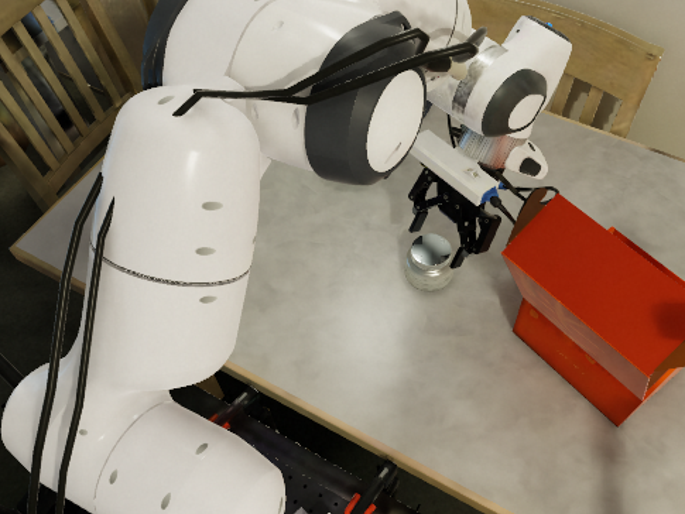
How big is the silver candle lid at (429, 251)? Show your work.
True size ≈ 6.3 cm
Opposite edges: (411, 248), (450, 255)
Apparent size = √((450 − 411)² + (255 − 248)²) = 40 px
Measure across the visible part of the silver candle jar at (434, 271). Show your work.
True size ≈ 7.9 cm
Opposite edges: (404, 267), (453, 274)
Apparent size = √((453 − 404)² + (274 − 267)²) = 49 px
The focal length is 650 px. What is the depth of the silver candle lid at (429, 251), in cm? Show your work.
Distance from the camera = focal length × true size ÷ apparent size = 650 × 6.3 ÷ 40 = 102.4 cm
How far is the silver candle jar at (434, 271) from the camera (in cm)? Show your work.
Distance from the camera = focal length × true size ÷ apparent size = 650 × 7.9 ÷ 49 = 104.8 cm
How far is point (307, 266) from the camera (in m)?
1.098
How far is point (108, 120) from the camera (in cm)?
165.2
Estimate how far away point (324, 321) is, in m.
1.043
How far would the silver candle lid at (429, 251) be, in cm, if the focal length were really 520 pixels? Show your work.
Distance from the camera = focal length × true size ÷ apparent size = 520 × 6.3 ÷ 40 = 81.9 cm
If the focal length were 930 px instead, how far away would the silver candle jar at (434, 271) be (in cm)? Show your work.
Distance from the camera = focal length × true size ÷ apparent size = 930 × 7.9 ÷ 49 = 149.9 cm
